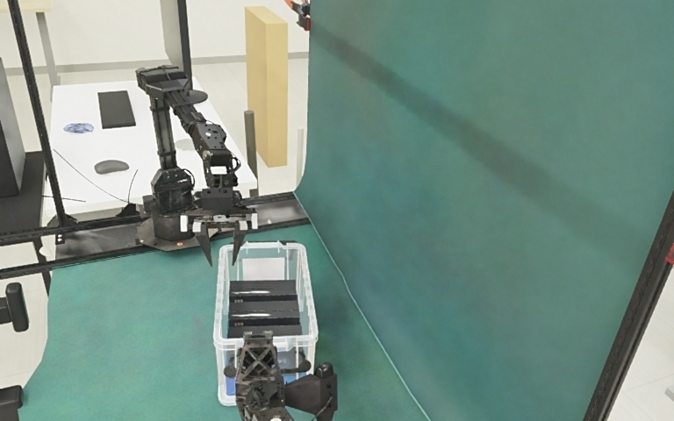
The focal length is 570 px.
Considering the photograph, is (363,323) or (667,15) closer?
(667,15)

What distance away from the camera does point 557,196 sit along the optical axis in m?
0.757

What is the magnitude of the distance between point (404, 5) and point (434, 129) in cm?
24.2

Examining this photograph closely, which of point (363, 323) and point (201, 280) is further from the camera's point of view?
point (201, 280)

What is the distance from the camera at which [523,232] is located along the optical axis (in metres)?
0.833

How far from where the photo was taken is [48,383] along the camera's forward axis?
3.613 ft

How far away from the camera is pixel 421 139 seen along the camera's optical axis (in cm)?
107.0

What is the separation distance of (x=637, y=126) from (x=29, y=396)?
1.111 m

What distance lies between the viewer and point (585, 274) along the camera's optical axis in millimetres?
731

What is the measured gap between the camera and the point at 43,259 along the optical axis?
1.619 meters

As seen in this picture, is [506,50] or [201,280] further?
[201,280]

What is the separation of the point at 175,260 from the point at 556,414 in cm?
99.6

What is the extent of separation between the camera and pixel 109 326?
124.7 centimetres

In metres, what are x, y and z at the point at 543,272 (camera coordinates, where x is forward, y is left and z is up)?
(0.805, -0.294, -0.088)

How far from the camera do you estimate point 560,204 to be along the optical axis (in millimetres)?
754

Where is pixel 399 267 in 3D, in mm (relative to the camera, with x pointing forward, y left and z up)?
(1237, -137, -126)

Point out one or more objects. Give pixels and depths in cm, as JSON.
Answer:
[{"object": "mouse", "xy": [103, 164], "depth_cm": 189.5}, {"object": "black box", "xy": [244, 308], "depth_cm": 115.1}]

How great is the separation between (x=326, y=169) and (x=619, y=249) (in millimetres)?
984
